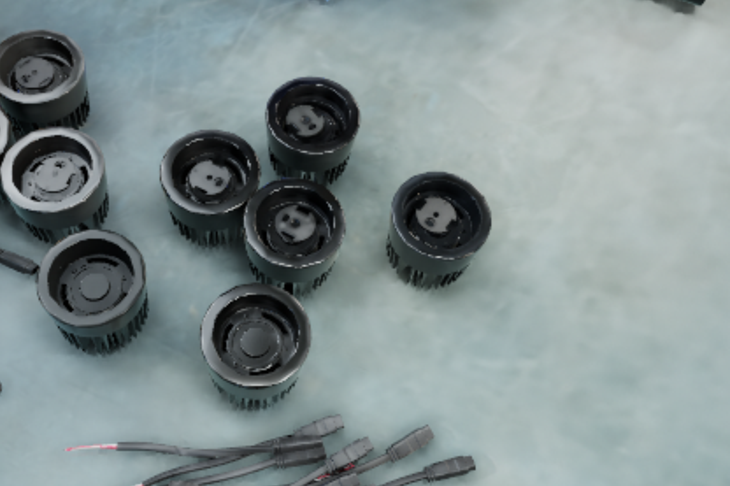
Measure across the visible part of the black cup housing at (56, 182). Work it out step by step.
Actual size ≈ 5.7 cm
Edges: (9, 200), (104, 165)
Size in pixels = √((104 − 9)² + (200 − 165)²) = 101 px
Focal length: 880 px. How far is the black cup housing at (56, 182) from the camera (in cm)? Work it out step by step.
Depth = focal length × actual size / size in pixels = 880 × 5.7 / 101 = 49.7 cm
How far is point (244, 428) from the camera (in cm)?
49.7
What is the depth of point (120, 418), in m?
0.49
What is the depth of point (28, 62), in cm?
57.7
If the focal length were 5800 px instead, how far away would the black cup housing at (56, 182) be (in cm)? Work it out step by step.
Depth = focal length × actual size / size in pixels = 5800 × 5.7 / 101 = 327.3 cm
